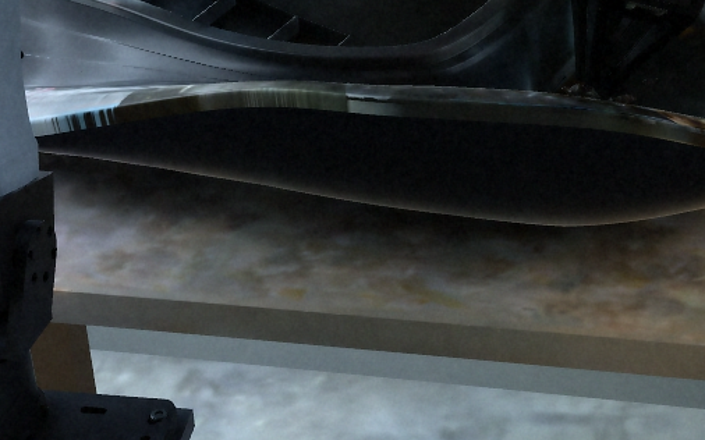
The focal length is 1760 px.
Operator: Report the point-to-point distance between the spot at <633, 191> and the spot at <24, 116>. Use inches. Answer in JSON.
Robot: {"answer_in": 14.1}
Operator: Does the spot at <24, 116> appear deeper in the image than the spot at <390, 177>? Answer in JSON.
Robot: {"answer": false}
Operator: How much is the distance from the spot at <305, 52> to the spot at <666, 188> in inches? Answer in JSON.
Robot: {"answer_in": 9.1}
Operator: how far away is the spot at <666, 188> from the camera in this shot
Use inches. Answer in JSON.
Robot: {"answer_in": 40.4}
